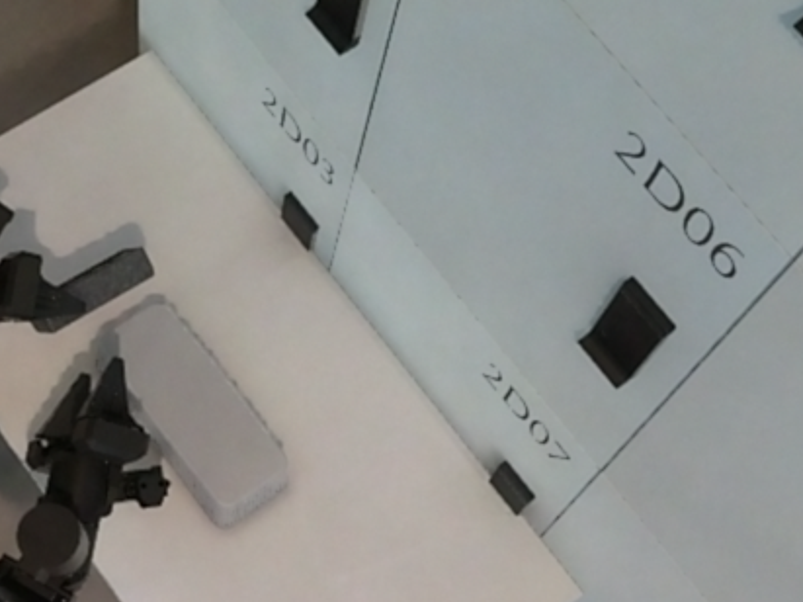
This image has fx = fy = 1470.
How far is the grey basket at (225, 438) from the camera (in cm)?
154.6
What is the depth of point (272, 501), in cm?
156.4
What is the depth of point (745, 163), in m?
0.948
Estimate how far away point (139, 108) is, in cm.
170.4
